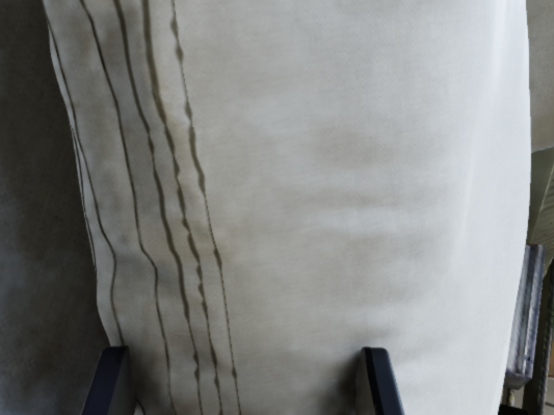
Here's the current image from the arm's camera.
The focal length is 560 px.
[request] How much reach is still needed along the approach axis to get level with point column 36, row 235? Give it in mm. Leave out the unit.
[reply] 33
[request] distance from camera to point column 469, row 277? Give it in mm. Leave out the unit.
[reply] 175
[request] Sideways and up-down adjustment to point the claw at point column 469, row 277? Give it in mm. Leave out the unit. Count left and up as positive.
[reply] [-70, 2]
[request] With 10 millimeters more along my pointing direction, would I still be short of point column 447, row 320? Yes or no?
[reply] Yes
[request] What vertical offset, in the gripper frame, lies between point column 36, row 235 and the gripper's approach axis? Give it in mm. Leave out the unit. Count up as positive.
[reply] 19
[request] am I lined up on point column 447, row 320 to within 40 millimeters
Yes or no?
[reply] No
